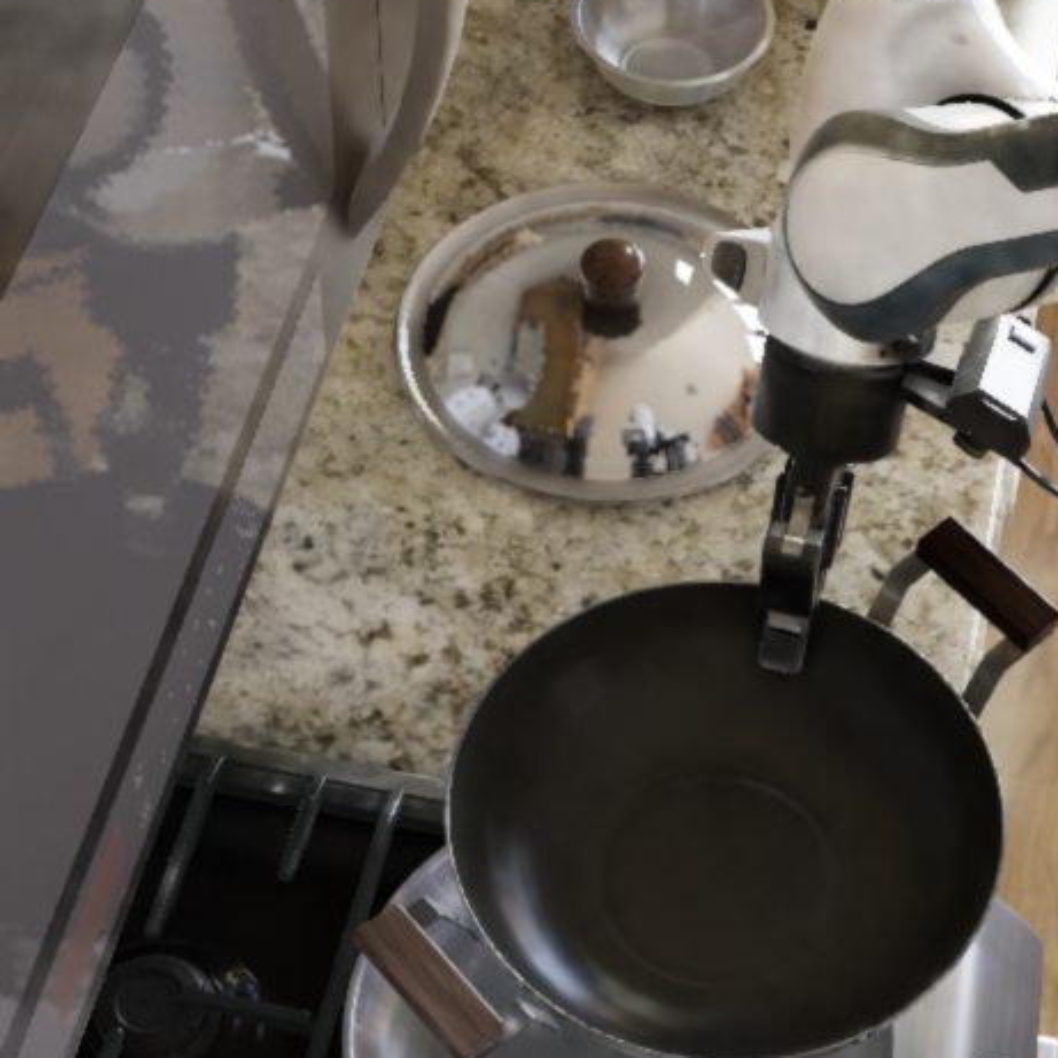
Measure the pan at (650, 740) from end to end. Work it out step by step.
Actual span ~ 26.7 cm
Opposite edges: (456, 887), (993, 762)
Apparent span = sqrt((993 - 456)**2 + (887 - 762)**2) = 551 px
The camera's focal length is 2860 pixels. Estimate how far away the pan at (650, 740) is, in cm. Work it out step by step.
Distance = focal length * actual span / apparent span = 2860 * 26.7 / 551 = 138.6 cm
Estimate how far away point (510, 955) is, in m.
1.340
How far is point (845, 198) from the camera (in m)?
1.205
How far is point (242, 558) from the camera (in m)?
0.974
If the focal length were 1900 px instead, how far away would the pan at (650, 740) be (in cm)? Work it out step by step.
Distance = focal length * actual span / apparent span = 1900 * 26.7 / 551 = 92.1 cm
